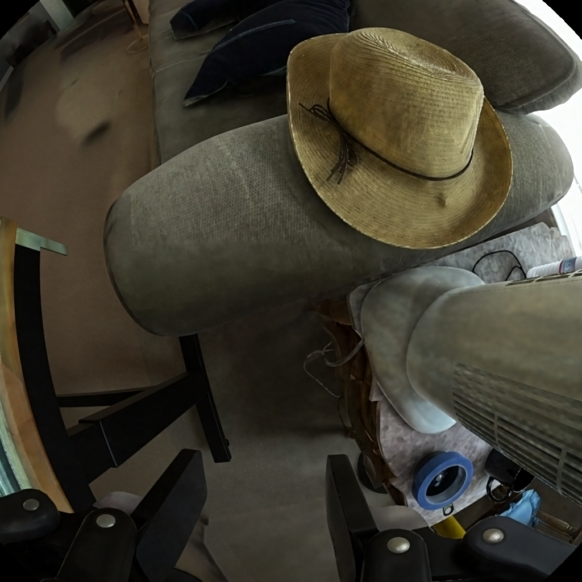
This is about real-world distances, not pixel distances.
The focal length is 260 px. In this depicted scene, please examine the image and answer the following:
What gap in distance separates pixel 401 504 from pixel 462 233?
0.532 meters

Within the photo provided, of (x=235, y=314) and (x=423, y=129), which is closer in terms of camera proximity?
(x=423, y=129)

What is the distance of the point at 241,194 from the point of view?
25.0cm

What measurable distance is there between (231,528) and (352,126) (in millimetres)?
1411

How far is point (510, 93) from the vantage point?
231 millimetres

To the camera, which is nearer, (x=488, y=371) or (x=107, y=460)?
(x=488, y=371)

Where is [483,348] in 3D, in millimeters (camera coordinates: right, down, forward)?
(147, 44, 162)

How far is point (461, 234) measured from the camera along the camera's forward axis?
9.48 inches

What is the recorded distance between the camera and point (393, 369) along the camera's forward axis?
32.7 cm

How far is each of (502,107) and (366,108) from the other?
1.075 ft

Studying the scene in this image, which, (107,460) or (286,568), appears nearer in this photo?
(107,460)

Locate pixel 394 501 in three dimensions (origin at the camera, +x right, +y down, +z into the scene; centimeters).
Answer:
(22.4, 45.6, 41.8)

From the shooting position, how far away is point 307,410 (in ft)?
2.936

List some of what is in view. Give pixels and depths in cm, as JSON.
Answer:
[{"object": "navy pillow", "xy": [224, 11], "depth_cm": 48.4}, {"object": "straw hat", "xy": [391, 144], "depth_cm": 19.8}, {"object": "blue tape roll", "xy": [441, 464], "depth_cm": 29.4}]

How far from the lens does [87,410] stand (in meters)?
0.876

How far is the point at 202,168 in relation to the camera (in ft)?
0.853

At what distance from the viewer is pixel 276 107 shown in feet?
1.642

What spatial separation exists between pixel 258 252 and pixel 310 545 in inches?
52.97
